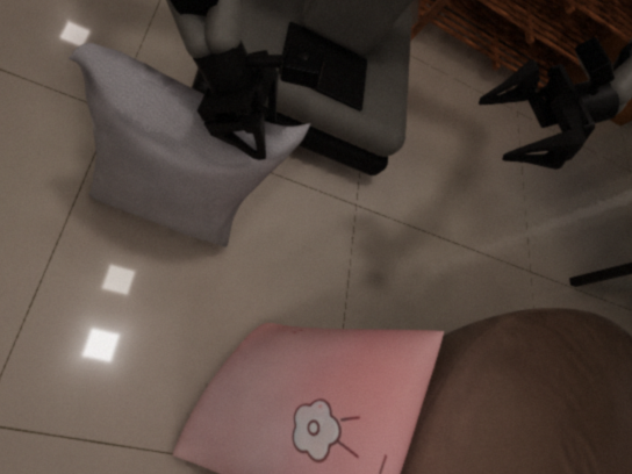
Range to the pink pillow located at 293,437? By my estimate, the pink pillow located at 293,437 is 57.9 cm from the camera.
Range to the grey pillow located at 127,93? By my estimate, the grey pillow located at 127,93 is 52.0 cm from the camera.
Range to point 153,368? By my estimate, point 153,368 is 80.9 cm from the camera.
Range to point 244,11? By my estimate, point 244,11 is 91.0 cm from the camera.
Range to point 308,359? By my estimate, point 308,359 is 66.8 cm from the camera.
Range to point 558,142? By my estimate, point 558,142 is 56.7 cm from the camera.
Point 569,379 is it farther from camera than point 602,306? No
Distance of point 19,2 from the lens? Relative to the camera, point 19,2 sits at a depth of 89.2 cm.
